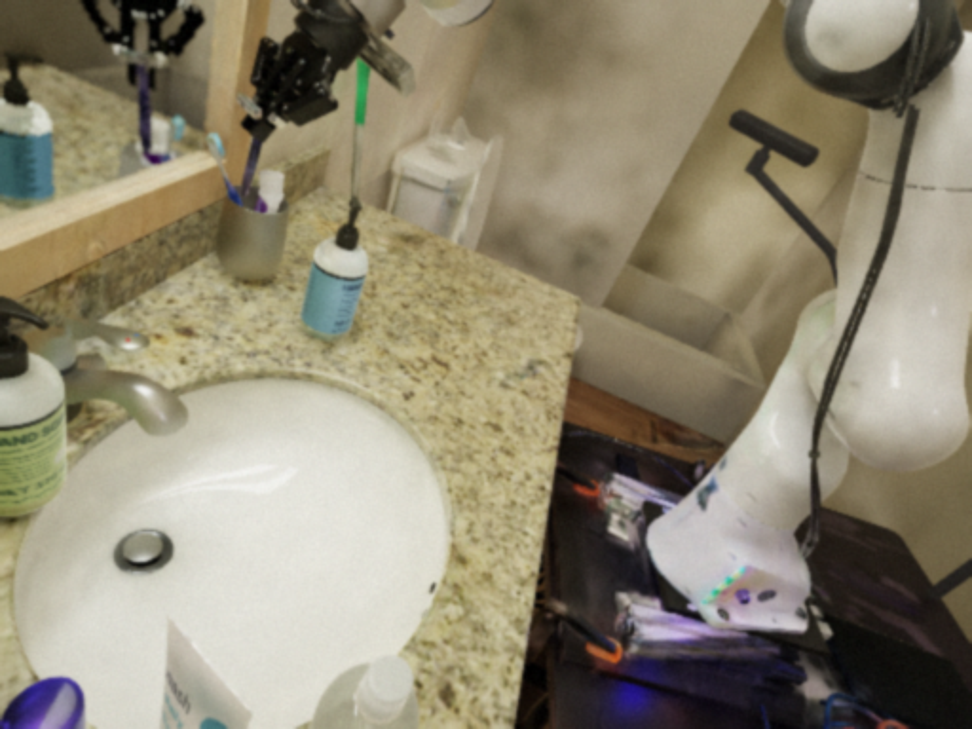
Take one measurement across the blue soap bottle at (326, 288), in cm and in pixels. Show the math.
Physical size ≈ 6.6 cm
Opposite edges: (307, 283), (360, 297)
Size in pixels = sqrt((360 - 307)^2 + (297 - 283)^2) = 55 px
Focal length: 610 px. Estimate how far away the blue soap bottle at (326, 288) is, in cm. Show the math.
Distance from the camera = focal length * physical size / size in pixels = 610 * 6.6 / 55 = 73.2 cm
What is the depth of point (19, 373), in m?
0.423
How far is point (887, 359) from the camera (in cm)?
52.5
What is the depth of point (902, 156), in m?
0.430
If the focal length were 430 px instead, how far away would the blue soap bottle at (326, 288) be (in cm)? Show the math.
Distance from the camera = focal length * physical size / size in pixels = 430 * 6.6 / 55 = 51.6 cm
